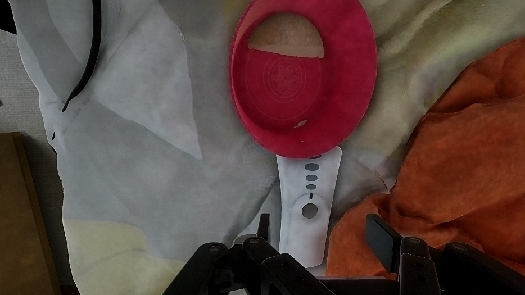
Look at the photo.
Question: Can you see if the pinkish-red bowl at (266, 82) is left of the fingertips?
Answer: yes

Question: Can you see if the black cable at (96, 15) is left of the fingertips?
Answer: yes

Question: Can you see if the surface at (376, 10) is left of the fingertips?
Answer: no

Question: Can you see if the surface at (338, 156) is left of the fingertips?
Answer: no

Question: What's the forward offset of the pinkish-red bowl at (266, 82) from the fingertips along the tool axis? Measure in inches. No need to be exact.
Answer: 2

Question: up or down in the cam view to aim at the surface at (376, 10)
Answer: up

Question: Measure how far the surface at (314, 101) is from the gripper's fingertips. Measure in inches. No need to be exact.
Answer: 5

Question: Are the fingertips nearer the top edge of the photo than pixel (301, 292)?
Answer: yes

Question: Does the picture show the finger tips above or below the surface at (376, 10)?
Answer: below

